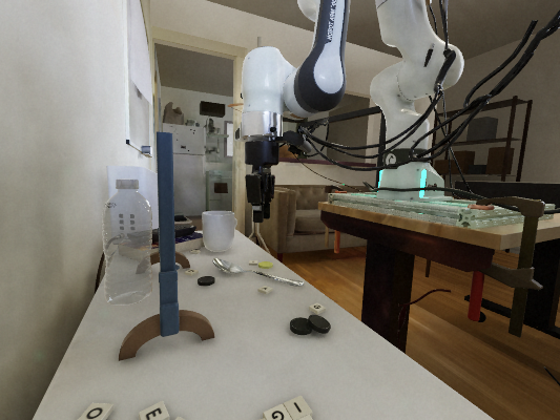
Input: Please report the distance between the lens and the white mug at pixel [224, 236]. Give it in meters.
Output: 0.657 m.
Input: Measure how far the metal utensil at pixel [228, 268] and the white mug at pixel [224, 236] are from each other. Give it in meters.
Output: 0.126 m.
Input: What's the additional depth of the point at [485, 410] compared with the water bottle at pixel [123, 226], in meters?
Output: 0.547 m.
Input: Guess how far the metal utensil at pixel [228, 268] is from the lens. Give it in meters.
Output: 0.549 m.
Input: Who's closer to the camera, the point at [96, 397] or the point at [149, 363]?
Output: The point at [96, 397].
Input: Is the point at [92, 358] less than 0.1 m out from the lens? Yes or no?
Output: No.
